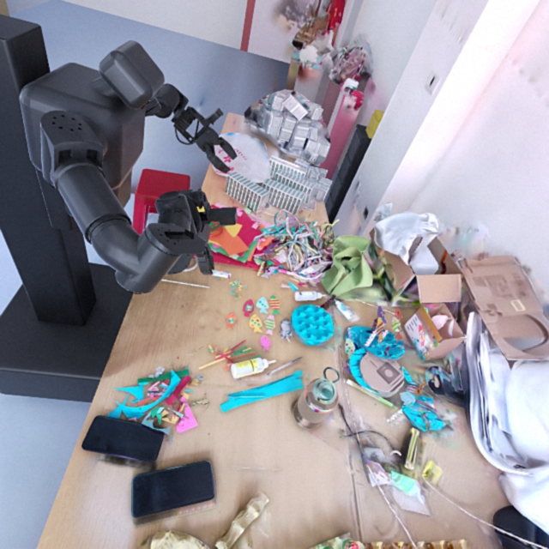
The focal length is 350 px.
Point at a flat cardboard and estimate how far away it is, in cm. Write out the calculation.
Location: (512, 322)
Edges: (483, 322), (538, 298)
Span in pixels = √((538 − 483)² + (322 − 298)²) = 60 px
Physical span ≈ 19.2 cm
Distance = focal length × physical span ÷ span in pixels = 350 × 19.2 ÷ 60 = 112.0 cm
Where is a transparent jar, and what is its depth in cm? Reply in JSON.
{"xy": [318, 391], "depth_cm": 81.7}
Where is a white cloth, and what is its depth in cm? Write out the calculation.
Location: (401, 226)
Edges: (374, 236), (431, 240)
Span in pixels = √((431 − 374)² + (240 − 236)²) = 57 px
Physical span ≈ 20.2 cm
Distance = focal length × physical span ÷ span in pixels = 350 × 20.2 ÷ 57 = 124.0 cm
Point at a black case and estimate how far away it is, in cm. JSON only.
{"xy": [526, 527], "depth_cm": 82.0}
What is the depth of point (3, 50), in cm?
71.5
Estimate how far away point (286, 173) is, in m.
1.623
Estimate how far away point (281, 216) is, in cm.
152.3
